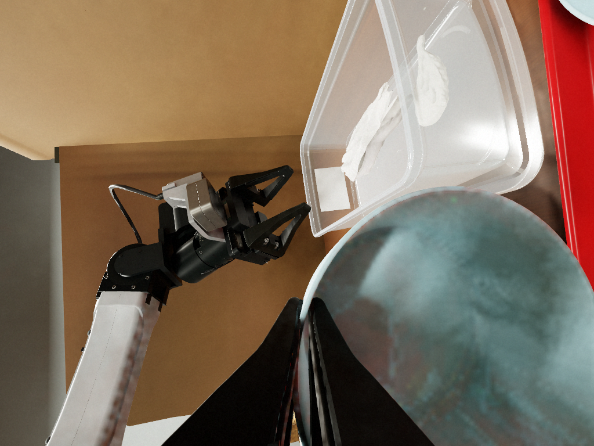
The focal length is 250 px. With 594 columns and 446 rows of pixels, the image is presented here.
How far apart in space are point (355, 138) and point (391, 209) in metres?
0.309

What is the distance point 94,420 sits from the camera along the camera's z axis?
0.241 m

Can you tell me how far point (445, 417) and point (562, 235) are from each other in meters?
0.156

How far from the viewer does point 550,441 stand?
0.096m

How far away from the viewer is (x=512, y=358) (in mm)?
118

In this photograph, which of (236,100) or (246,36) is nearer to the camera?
(246,36)

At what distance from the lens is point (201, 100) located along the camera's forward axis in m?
0.573

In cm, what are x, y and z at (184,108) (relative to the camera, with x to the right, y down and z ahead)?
(-26.7, -27.1, 59.5)

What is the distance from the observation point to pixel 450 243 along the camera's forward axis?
12.9 centimetres

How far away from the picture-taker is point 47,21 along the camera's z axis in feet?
1.175

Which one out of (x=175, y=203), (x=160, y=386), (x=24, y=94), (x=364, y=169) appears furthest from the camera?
(x=160, y=386)

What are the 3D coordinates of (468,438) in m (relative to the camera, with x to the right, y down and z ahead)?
(0.075, 0.095, 0.111)

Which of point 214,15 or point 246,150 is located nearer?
point 214,15

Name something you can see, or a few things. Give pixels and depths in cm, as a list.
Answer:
- white crumpled napkin (384, 121): 31.3 cm

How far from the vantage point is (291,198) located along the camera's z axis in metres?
0.773

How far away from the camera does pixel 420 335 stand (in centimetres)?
13.0

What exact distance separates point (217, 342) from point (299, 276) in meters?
0.290

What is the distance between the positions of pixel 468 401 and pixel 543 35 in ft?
0.736
